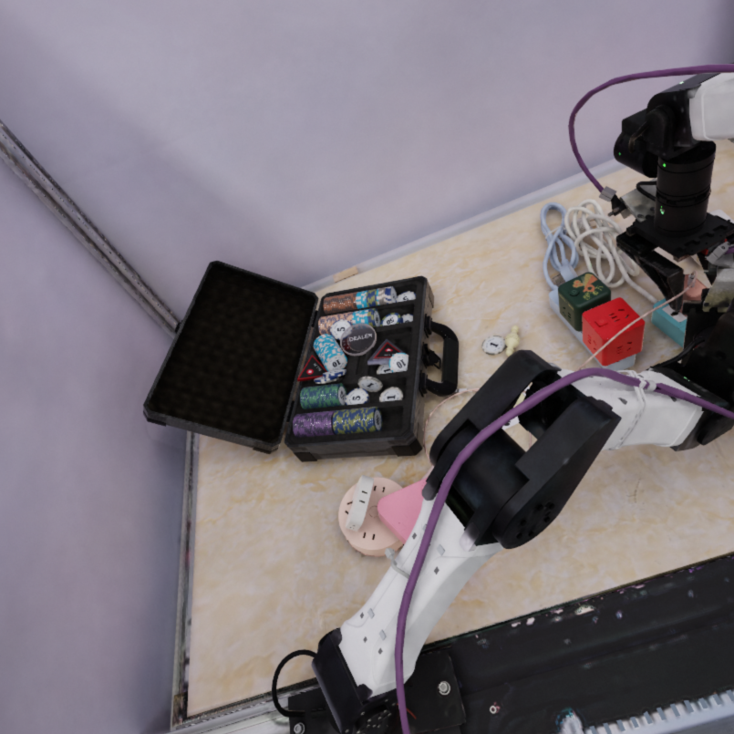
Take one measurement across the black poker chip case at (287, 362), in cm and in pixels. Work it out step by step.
Actual span ≈ 46.8 cm
Endpoints: (167, 354), (457, 375)
Span in pixels = sqrt((457 - 167)^2 + (375 - 354)^2) = 291 px
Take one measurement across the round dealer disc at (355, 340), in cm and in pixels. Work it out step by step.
Actual span ≈ 6.2 cm
Endpoints: (341, 347), (374, 331)
Span in pixels = sqrt((374 - 341)^2 + (347 - 331)^2) = 37 px
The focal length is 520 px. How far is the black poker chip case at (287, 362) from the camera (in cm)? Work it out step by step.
Distance from the camera = focal length * actual span / span in pixels = 520 * 46.8 / 291 = 83.6 cm
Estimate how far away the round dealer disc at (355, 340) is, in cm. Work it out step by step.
Distance from the camera = focal length * actual span / span in pixels = 520 * 6.2 / 37 = 87.1 cm
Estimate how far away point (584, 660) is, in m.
0.558
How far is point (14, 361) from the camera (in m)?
0.688
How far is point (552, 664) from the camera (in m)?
0.565
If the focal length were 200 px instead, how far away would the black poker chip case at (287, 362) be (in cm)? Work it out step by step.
Distance from the camera = focal length * actual span / span in pixels = 200 * 46.8 / 291 = 32.2 cm
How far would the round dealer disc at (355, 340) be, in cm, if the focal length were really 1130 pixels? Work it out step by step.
Distance from the camera = focal length * actual span / span in pixels = 1130 * 6.2 / 37 = 189.4 cm
